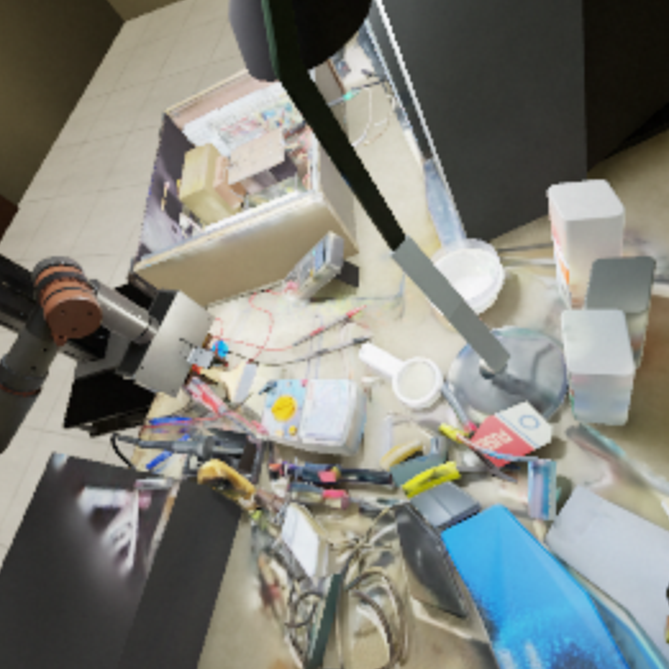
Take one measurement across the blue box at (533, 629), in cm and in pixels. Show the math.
True size ≈ 11.3 cm
Edge pixels: (493, 650), (591, 601)
Size in pixels = √((591 - 493)² + (650 - 601)²) = 110 px
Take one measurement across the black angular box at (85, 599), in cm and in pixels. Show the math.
True size ≈ 30.7 cm
Edge pixels: (2, 562), (202, 651)
Size in pixels = √((202 - 2)² + (651 - 562)²) = 219 px
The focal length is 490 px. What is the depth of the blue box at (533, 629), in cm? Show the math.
Depth = focal length · true size / size in pixels = 490 · 11.3 / 110 = 50.3 cm
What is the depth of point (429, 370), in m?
0.69
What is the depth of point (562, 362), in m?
0.62
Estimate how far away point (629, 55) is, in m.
0.61
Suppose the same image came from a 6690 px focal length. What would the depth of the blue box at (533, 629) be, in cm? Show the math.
Depth = focal length · true size / size in pixels = 6690 · 11.3 / 110 = 687.2 cm
